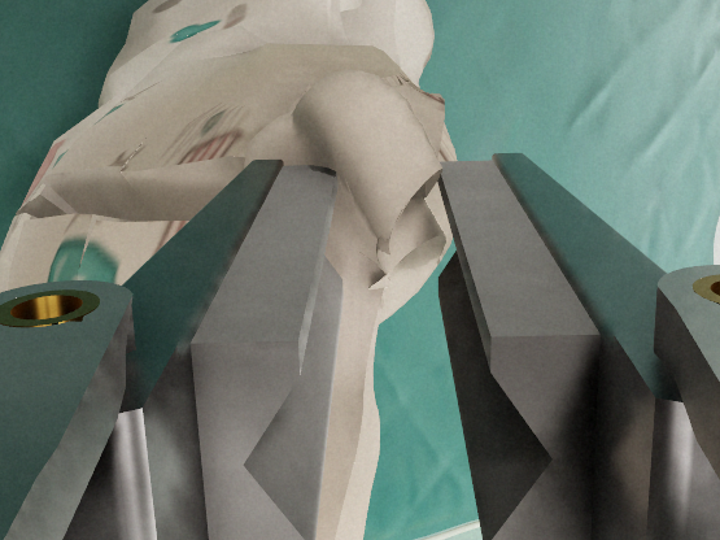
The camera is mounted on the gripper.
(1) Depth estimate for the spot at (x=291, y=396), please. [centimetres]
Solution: 8.1
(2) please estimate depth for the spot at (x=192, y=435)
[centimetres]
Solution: 6.2
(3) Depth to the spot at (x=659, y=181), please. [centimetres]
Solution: 45.6
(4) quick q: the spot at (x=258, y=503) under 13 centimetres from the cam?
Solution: yes
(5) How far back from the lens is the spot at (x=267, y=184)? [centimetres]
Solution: 10.5
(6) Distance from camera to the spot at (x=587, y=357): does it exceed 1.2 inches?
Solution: yes
